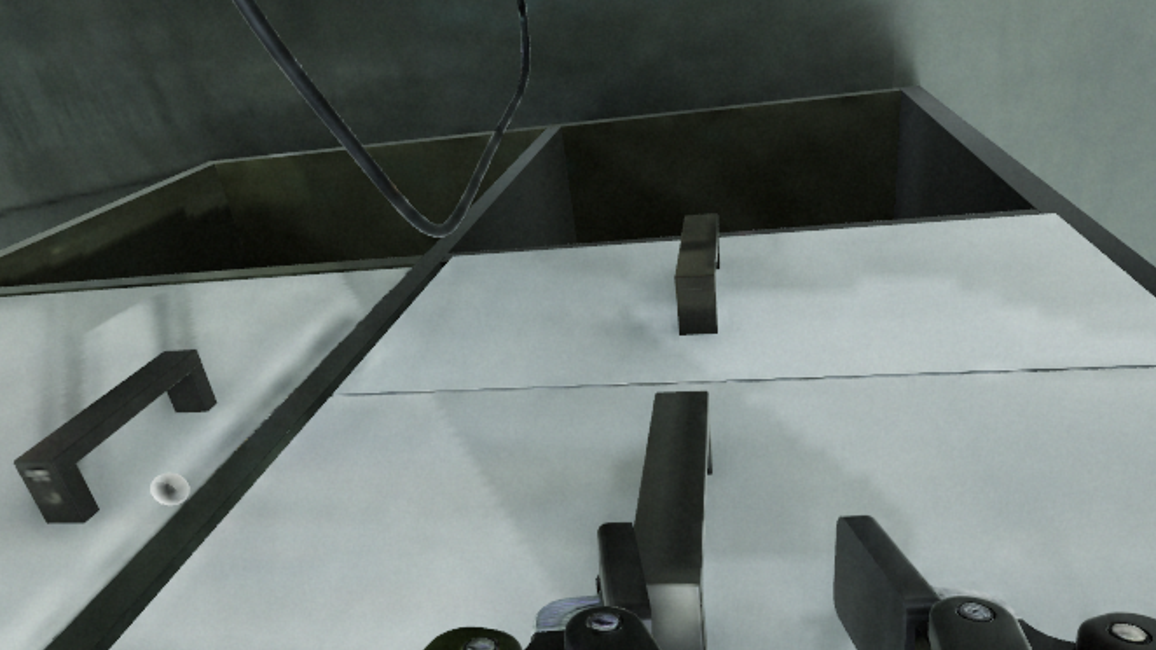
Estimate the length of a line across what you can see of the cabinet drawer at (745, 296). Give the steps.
True size: about 31.9 cm
Edge pixels: (406, 309), (1138, 283)
Size in the image = sqrt((1138 - 406)^2 + (309 - 283)^2) = 732 px
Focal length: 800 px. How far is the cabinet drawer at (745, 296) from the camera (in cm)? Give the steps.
Depth = focal length * true size / size in the image = 800 * 31.9 / 732 = 34.9 cm
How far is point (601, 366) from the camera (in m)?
0.316
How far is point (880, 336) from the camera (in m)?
0.308
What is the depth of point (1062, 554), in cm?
19.4
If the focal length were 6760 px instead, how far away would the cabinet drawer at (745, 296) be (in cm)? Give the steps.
Depth = focal length * true size / size in the image = 6760 * 31.9 / 732 = 294.6 cm
